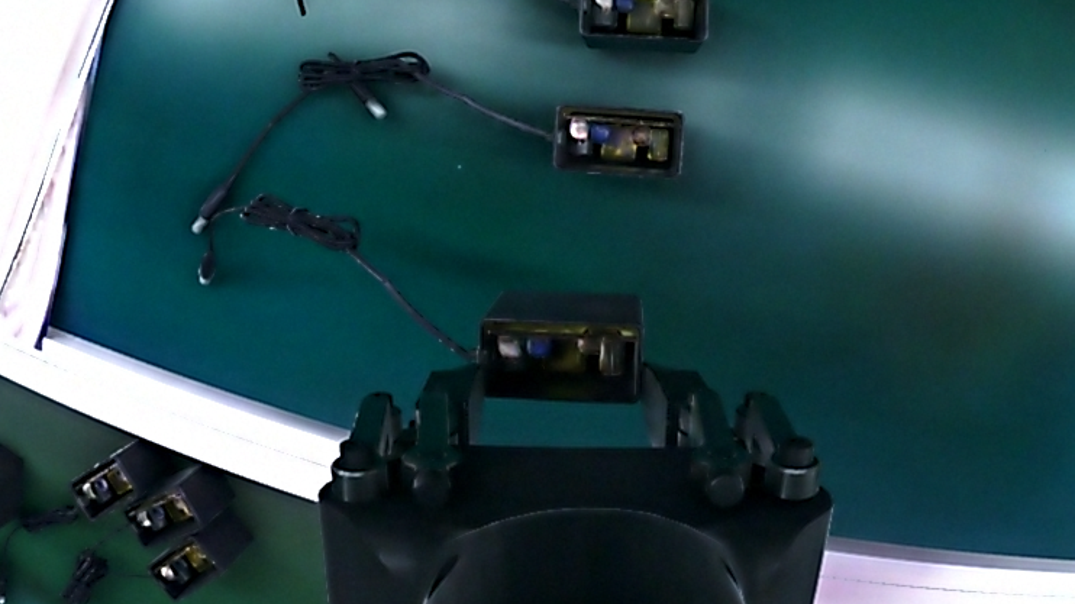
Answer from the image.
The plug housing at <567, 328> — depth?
22.7 cm.
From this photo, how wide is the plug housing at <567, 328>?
4.9 cm.
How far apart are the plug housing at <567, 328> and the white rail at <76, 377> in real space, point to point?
30.3 cm.
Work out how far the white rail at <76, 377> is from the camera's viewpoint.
36.1 cm.
